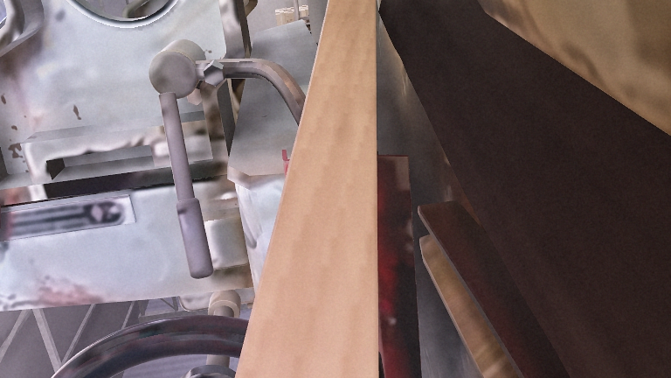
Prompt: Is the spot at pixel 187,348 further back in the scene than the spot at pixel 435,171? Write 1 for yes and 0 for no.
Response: 0

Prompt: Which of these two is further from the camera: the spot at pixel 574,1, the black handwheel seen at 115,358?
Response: The black handwheel seen at 115,358

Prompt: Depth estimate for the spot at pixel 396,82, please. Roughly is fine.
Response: Roughly 53 cm

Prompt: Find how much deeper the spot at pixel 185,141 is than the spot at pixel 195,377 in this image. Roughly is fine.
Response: Roughly 7 cm

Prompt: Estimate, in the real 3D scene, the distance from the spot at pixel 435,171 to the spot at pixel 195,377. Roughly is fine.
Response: Roughly 23 cm

